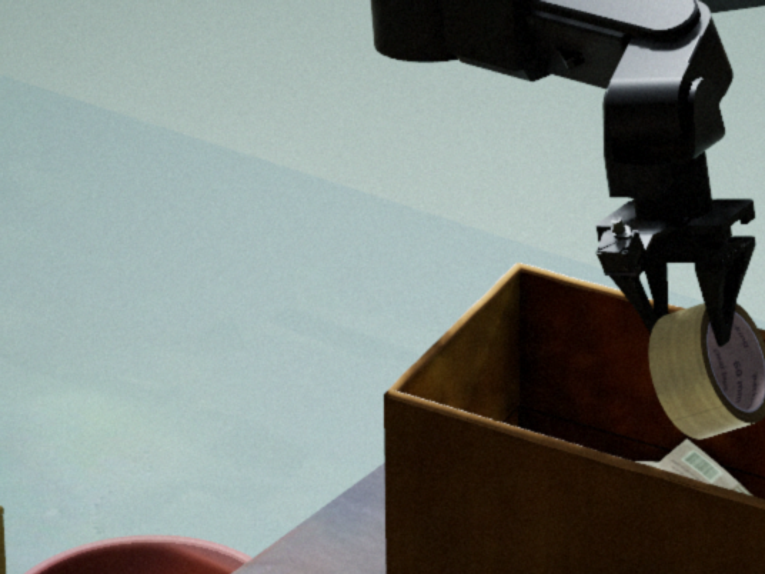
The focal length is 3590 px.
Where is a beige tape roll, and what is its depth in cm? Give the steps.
Location: (690, 384)
Opposite edges: (692, 307), (729, 431)
Span in the image = √((729 - 692)² + (431 - 307)²) = 129 px
Real span ≈ 9.5 cm
Depth = focal length · real span / span in the image = 3590 · 9.5 / 129 = 264.4 cm
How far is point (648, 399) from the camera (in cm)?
295.8
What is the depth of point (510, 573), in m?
2.816
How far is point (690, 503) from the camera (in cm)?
269.6
